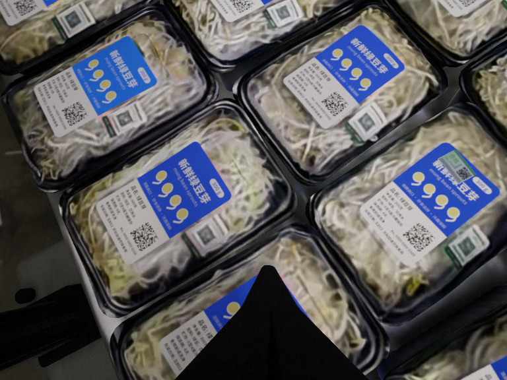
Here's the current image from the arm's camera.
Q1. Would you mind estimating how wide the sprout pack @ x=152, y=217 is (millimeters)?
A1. Roughly 122 mm.

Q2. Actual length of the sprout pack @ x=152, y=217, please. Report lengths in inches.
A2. Roughly 7.2 in at its longest.

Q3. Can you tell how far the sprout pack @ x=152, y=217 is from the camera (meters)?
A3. Close to 0.236 m.

